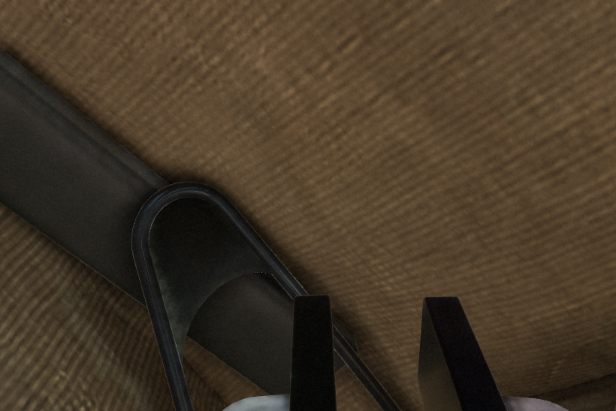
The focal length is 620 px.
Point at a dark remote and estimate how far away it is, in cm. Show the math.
Pixel: (61, 148)
Endpoints: (28, 223), (97, 127)
Span in the image = √((97 − 28)² + (223 − 127)²) = 118 px
Real span ≈ 4.8 cm
Depth = focal length × real span / span in the image = 620 × 4.8 / 118 = 25.2 cm
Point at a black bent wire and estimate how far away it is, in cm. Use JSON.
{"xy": [166, 249], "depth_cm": 24.0}
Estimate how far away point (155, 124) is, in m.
0.243
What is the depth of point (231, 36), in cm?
20.9
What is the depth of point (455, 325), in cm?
11.3
